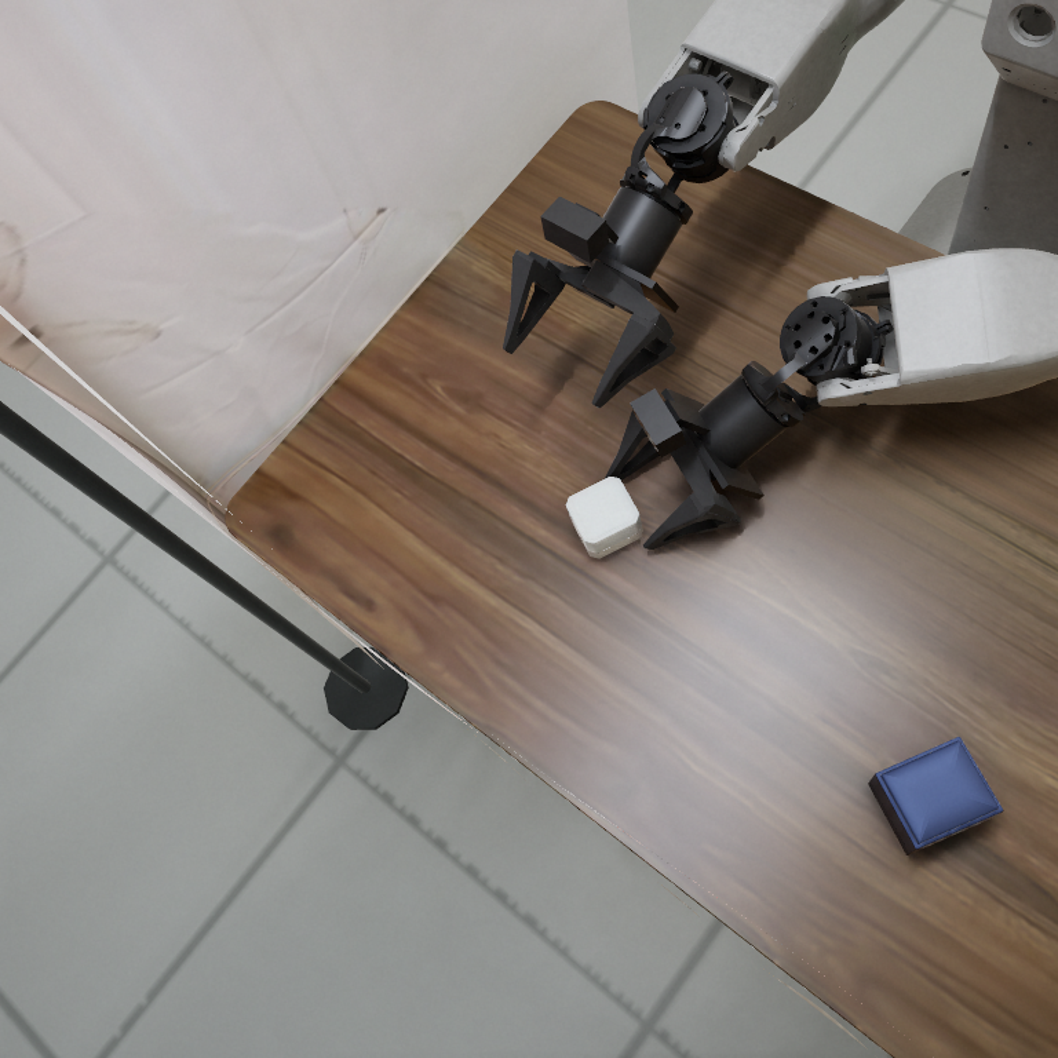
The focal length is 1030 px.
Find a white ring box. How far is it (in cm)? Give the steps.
Location: (599, 533)
Edges: (589, 486), (620, 548)
Size in the image = sqrt((620 - 589)**2 + (548 - 486)**2) = 69 px
Real size ~ 6.1 cm
Distance from the camera = focal length * real size / size in the image = 1030 * 6.1 / 69 = 91.1 cm
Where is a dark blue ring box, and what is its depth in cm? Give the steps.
Location: (941, 785)
Edges: (886, 817), (982, 774)
Size in the image = sqrt((982 - 886)**2 + (817 - 774)**2) = 105 px
Real size ~ 7.6 cm
Distance from the camera = focal length * real size / size in the image = 1030 * 7.6 / 105 = 74.6 cm
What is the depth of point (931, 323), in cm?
75.1
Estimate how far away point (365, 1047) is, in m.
1.47
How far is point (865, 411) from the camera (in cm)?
90.8
